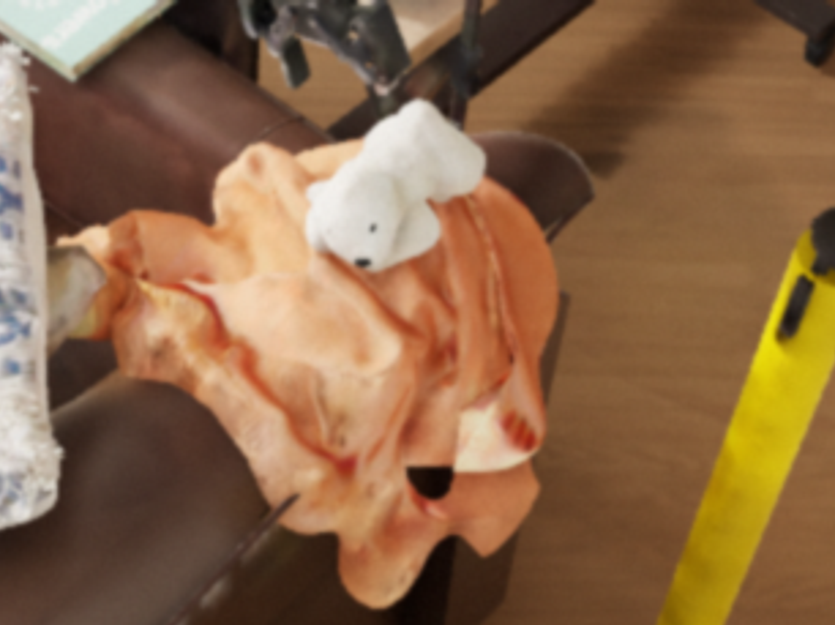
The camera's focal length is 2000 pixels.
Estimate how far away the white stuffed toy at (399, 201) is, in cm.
160.7
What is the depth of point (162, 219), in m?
1.72
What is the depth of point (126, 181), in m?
2.11
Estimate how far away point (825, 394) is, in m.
2.81
